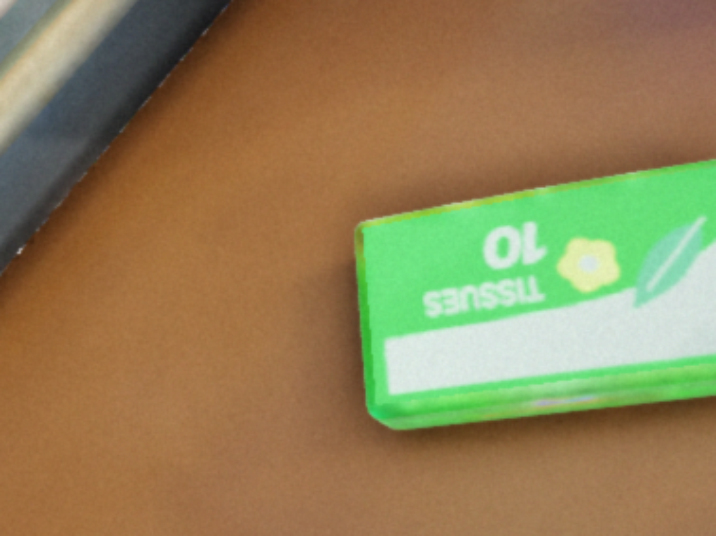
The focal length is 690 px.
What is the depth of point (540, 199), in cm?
14.8
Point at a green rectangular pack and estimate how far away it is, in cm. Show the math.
Location: (504, 339)
Opposite edges: (561, 184), (586, 408)
Span in pixels = √((586 - 561)² + (408 - 184)²) = 225 px
Physical span ≈ 4.7 cm
Distance = focal length × physical span / span in pixels = 690 × 4.7 / 225 = 14.4 cm
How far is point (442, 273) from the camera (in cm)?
14.7
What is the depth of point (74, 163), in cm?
19.9
